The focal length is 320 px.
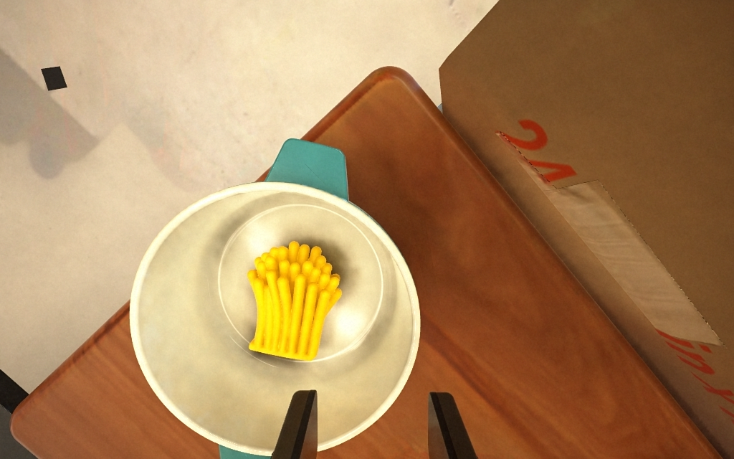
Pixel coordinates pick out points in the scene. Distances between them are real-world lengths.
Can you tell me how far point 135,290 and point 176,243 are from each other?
24mm

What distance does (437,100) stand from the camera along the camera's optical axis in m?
0.904

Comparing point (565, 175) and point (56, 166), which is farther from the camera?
point (56, 166)

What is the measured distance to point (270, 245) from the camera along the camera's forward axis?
0.189 m

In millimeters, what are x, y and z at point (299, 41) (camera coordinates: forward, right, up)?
(877, -187, 518)

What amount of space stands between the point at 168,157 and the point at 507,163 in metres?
0.982

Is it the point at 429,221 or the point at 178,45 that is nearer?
the point at 429,221

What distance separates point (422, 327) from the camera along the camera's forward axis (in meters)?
0.201

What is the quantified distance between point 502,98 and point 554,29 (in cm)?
4.3

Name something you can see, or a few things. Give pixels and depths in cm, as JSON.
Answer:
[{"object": "yellow toy", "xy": [290, 289], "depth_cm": 17.3}]

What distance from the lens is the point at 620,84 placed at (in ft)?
0.410

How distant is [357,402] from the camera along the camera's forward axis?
0.522 ft

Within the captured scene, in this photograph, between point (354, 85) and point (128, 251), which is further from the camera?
point (128, 251)

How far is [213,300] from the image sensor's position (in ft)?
0.629

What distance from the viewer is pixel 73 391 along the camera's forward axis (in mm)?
204

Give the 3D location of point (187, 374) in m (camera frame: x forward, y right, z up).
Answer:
(0.156, -0.088, -0.071)

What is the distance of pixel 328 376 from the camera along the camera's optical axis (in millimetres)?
193

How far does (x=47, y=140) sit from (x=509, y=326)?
126.3 cm
